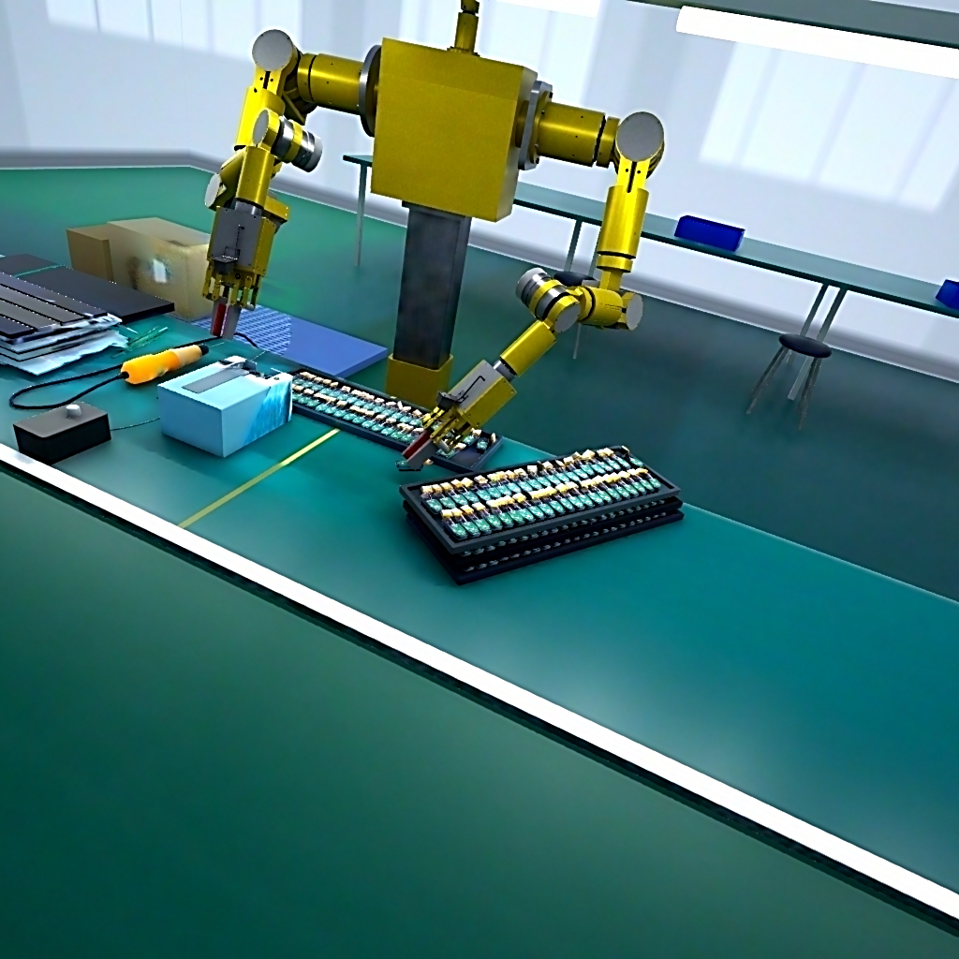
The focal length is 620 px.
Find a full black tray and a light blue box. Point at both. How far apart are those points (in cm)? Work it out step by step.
Full black tray: pixel (660, 507), depth ≈ 108.8 cm
Light blue box: pixel (244, 405), depth ≈ 103.7 cm
Offset across the image ≈ 72.9 cm
Depth offset = 108.8 - 103.7 = 5.1 cm
Straight-line distance = √(offset across the image² + depth offset²) = √(72.9² + 5.1²) = 73.1 cm
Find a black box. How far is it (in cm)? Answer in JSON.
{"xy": [83, 434], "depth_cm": 96.7}
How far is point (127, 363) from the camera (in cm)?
116.7
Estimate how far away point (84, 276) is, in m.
1.565
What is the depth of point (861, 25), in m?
0.746
